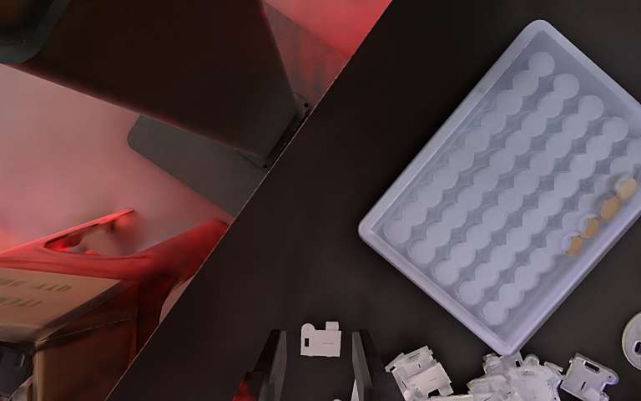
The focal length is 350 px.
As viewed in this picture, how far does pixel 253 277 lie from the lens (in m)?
0.175

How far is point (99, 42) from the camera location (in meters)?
0.191

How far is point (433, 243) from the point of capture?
6.51 inches

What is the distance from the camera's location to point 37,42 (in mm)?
162

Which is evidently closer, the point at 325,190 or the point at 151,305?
the point at 325,190

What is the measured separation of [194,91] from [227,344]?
237 mm

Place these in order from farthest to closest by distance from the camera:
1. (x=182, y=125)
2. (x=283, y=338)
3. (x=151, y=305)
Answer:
(x=151, y=305) → (x=182, y=125) → (x=283, y=338)

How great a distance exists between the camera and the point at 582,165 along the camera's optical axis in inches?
6.41

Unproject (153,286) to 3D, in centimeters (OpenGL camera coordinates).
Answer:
(-26.2, -13.5, -54.1)

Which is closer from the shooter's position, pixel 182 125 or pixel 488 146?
pixel 488 146

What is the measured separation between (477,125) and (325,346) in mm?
131

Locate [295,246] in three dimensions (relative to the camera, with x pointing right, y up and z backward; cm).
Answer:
(-1.2, -2.3, -17.4)

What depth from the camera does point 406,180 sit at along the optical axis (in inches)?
6.29

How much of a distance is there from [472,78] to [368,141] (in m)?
0.059

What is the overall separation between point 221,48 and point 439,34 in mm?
219

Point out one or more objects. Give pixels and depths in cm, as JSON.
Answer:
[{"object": "flat plastic plate", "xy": [322, 338], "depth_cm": 17.3}, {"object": "white tray", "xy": [513, 195], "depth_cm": 16.4}]

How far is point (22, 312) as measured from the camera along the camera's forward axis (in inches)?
15.20

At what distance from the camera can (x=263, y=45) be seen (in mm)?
401
